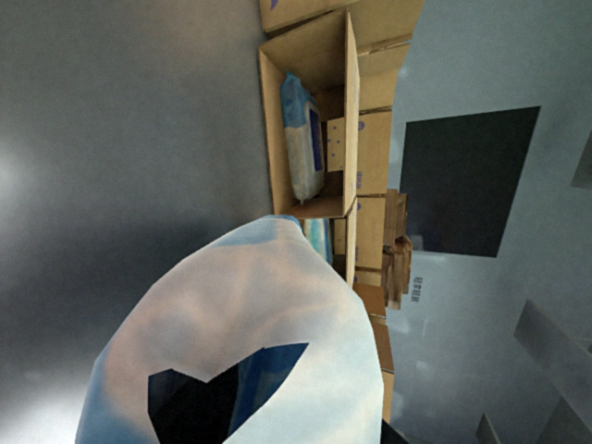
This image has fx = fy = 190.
The depth at the brown cardboard box at [378, 58] is 10.0 inches.
The depth of point [334, 158] is 17.5 inches.
The wipe pack at [302, 135] lies at roughly 9.2 inches from the camera.
Seen from the camera, point [379, 19] lies at a depth of 7.3 inches.
Relative to the camera, point [59, 144] sits at a depth of 2.7 inches.
